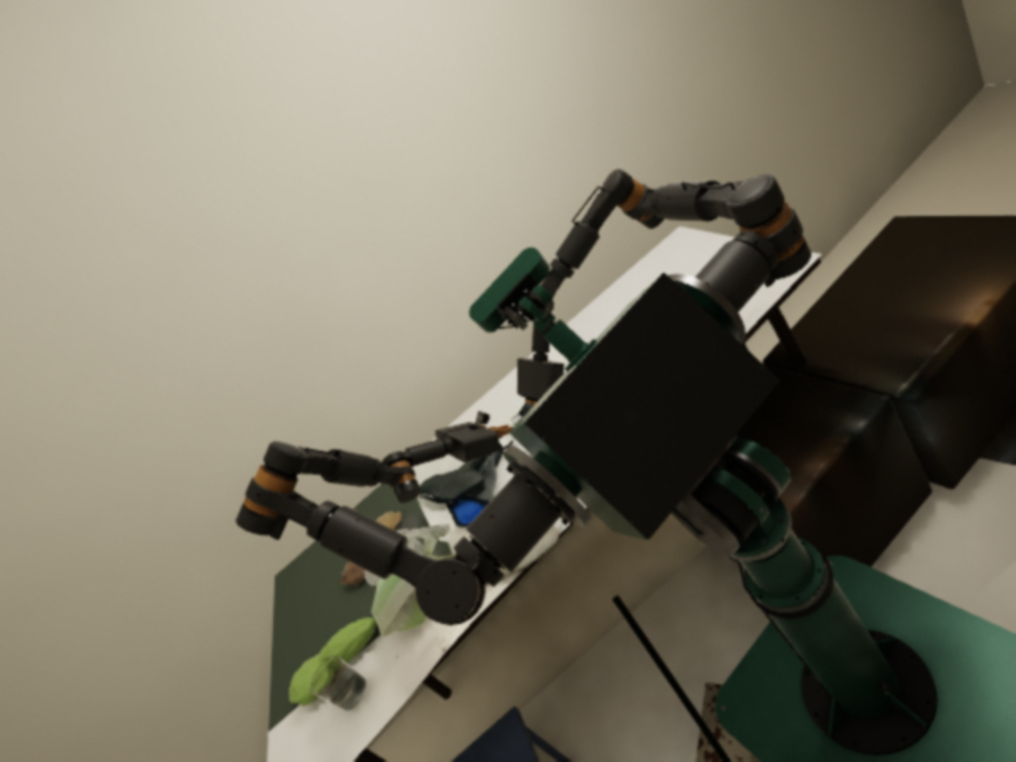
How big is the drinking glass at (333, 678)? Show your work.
Real span ≈ 12.0 cm
Edge pixels: (316, 670), (364, 695)
Span in pixels = √((364 - 316)² + (695 - 670)²) = 54 px
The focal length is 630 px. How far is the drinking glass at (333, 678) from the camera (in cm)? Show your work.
Distance = focal length × real span / span in pixels = 630 × 12.0 / 54 = 140.0 cm
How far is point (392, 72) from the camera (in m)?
1.85
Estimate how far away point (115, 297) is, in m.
1.68
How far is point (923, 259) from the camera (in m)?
1.86
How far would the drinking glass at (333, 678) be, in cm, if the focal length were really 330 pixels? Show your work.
Distance = focal length × real span / span in pixels = 330 × 12.0 / 54 = 73.3 cm
